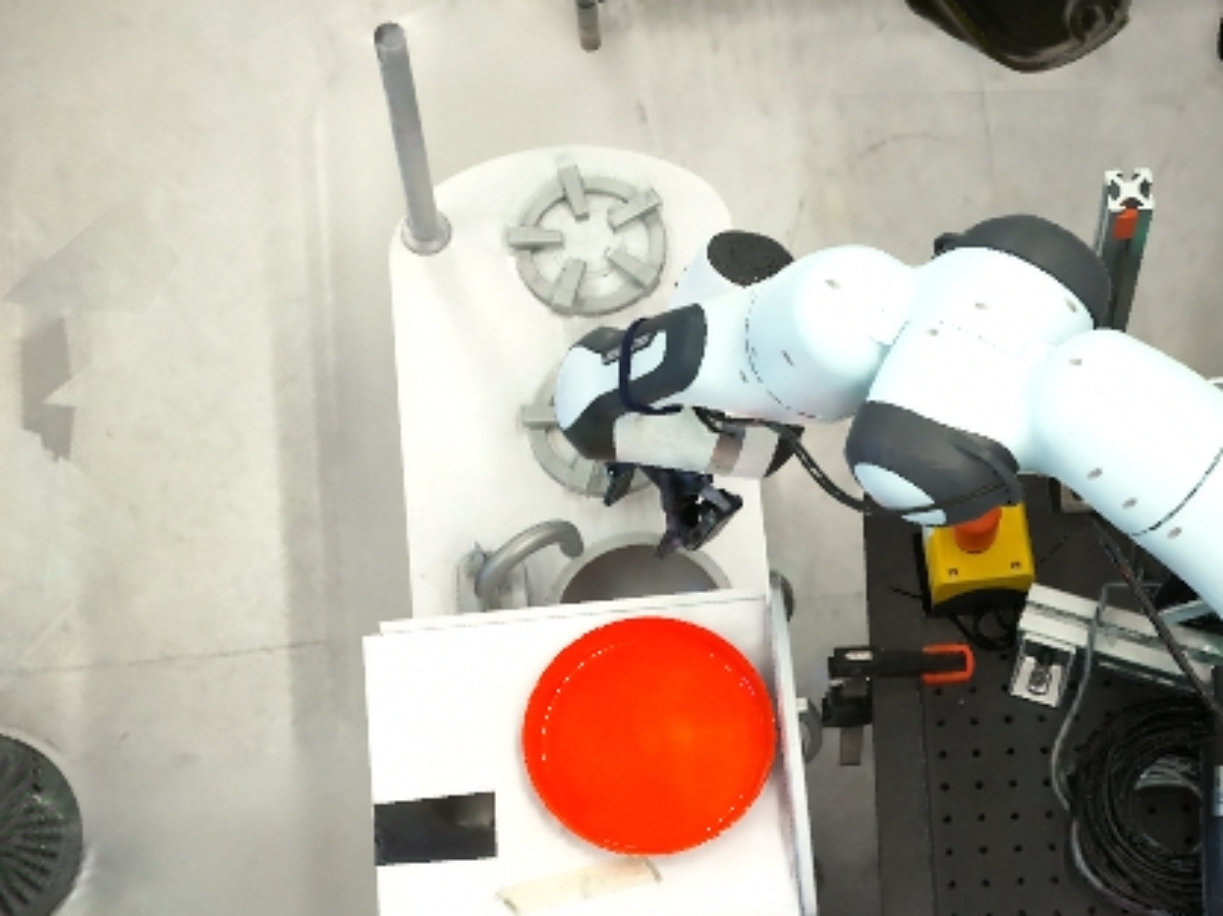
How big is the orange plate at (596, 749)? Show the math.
Actual span ≈ 18.3 cm
Edges: (521, 736), (774, 736)
Apparent span = 774 - 521 = 253 px
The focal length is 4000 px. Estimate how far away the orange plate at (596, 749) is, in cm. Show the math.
Distance = focal length * actual span / apparent span = 4000 * 18.3 / 253 = 289.3 cm
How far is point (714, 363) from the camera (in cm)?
274.4
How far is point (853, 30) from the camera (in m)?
4.05
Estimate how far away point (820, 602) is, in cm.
381.4
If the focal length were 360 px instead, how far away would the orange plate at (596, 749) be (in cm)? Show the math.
Distance = focal length * actual span / apparent span = 360 * 18.3 / 253 = 26.0 cm
